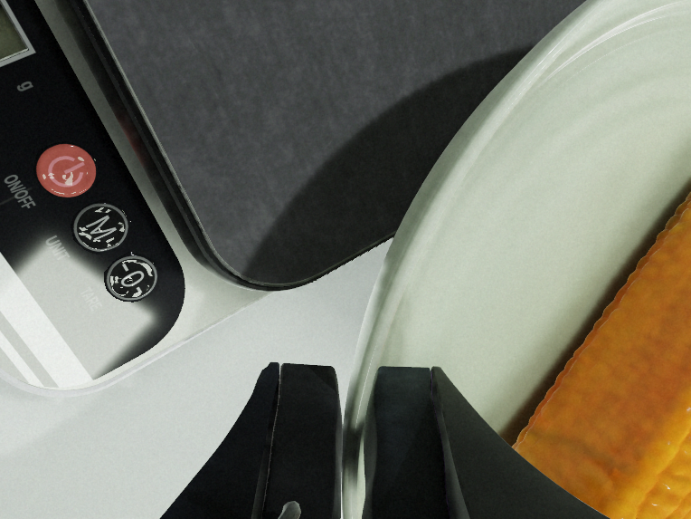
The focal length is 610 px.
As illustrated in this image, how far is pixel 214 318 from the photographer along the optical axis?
0.523 ft

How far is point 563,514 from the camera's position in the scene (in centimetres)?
6.9

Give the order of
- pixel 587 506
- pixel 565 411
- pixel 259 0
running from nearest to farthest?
pixel 587 506 < pixel 259 0 < pixel 565 411

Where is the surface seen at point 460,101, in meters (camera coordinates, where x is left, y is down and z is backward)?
(-0.028, -0.039, -0.151)

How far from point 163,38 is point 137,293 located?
6.1 centimetres

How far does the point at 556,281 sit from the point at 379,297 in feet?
0.210

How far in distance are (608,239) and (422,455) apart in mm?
85

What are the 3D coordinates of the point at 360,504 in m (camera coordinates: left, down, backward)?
(-0.003, 0.049, -0.123)

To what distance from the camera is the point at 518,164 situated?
0.129 m

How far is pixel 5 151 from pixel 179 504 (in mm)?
87

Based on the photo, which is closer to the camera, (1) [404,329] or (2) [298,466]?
(2) [298,466]

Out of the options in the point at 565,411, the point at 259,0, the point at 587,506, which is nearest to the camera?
the point at 587,506

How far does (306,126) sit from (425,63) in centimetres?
3.3

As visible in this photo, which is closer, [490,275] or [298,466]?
[298,466]

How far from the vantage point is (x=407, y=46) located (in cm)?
14.0

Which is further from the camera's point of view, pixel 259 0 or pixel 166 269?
pixel 166 269

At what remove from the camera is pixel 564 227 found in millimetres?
141

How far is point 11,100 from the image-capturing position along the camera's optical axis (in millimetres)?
123

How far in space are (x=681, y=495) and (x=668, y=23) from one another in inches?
3.94

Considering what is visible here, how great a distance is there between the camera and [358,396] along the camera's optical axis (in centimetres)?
10.0

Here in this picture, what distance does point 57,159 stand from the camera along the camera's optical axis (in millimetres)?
129

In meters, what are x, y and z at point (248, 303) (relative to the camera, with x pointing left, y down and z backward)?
(0.026, 0.012, -0.162)

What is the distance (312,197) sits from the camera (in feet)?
0.468
